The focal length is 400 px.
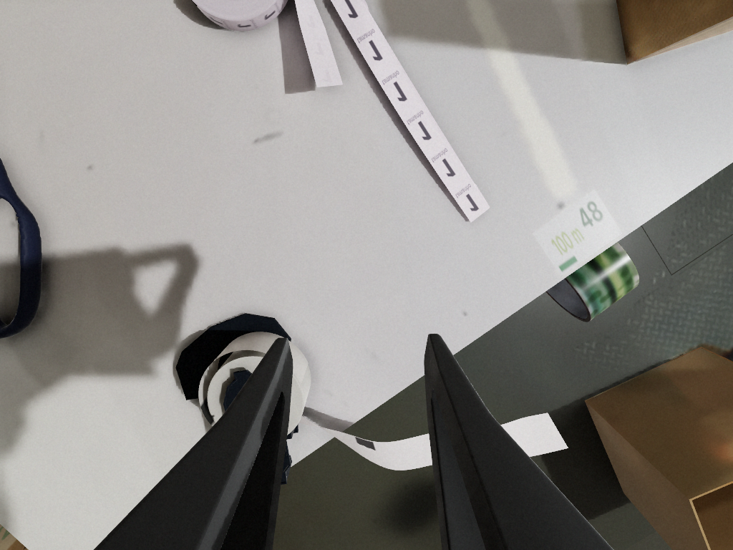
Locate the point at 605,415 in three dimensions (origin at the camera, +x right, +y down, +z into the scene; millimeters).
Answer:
(717, 421, 1190)

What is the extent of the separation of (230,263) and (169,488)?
202 millimetres

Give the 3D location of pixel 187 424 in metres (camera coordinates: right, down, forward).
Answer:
(-0.127, 0.106, 0.281)

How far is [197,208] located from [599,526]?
1.721 metres

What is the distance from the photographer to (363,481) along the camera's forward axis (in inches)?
52.83

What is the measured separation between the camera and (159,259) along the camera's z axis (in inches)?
10.14

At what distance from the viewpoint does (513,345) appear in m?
1.246

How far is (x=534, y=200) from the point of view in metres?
0.251

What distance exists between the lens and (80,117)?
240 mm

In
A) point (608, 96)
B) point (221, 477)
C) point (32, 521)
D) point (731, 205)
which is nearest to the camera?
point (221, 477)

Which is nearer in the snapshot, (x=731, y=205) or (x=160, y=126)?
(x=160, y=126)

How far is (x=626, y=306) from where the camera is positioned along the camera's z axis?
1.221 metres

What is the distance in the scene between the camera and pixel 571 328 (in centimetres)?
123.5

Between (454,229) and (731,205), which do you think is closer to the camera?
(454,229)

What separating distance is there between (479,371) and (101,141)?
1210 millimetres

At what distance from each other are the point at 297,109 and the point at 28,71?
0.160 metres

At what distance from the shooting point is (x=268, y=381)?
0.317 feet
